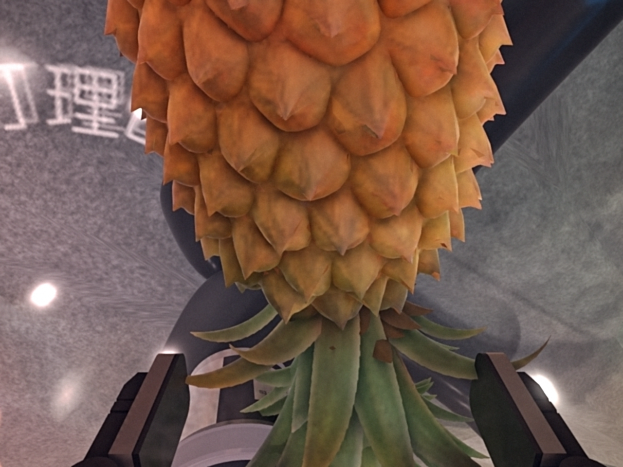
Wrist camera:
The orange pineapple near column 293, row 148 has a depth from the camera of 0.09 m.
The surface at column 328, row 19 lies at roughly 0.08 m from the camera.
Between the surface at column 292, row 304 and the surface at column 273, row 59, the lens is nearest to the surface at column 273, row 59.
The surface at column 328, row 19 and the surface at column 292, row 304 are 0.07 m apart.
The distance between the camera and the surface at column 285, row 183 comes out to 0.09 m.
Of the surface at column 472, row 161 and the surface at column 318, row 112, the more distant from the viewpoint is the surface at column 472, row 161.
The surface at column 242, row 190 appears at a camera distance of 0.10 m.
